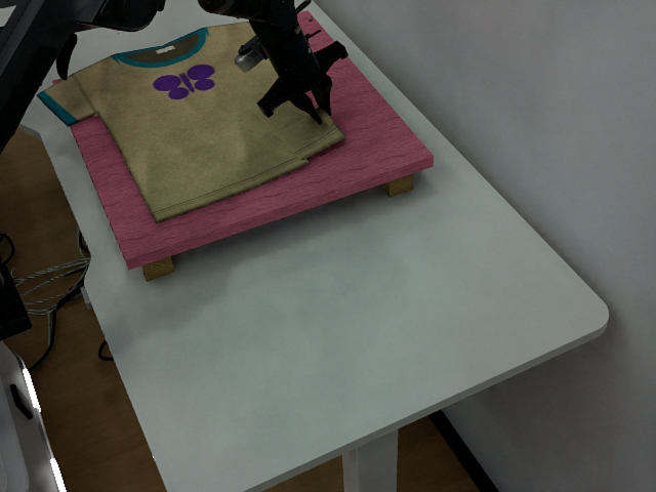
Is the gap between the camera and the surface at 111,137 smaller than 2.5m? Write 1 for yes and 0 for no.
1
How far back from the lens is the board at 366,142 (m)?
1.28m
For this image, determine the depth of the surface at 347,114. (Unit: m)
1.33m
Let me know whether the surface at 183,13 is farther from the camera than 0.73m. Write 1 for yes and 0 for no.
1
